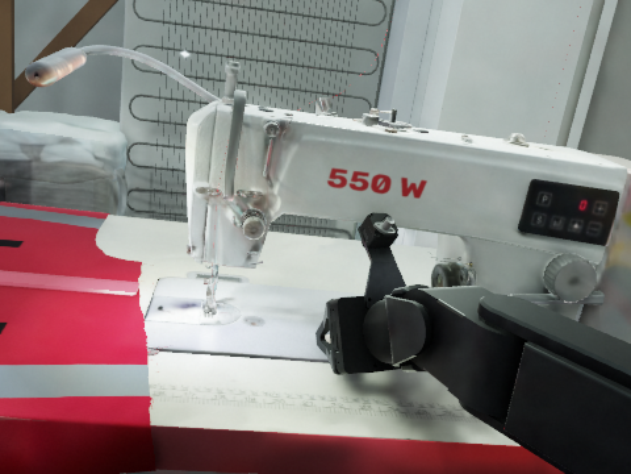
**Depth reading at the metallic grey pressure screw at (x=230, y=70)?**
Roughly 22.8 inches from the viewpoint.

**Camera-to-grey machine lamp at (x=53, y=62) range?**
18.8 inches.

**Tell me the distance between the camera and the grey sewing machine dial at (x=573, y=277).**
About 23.1 inches.

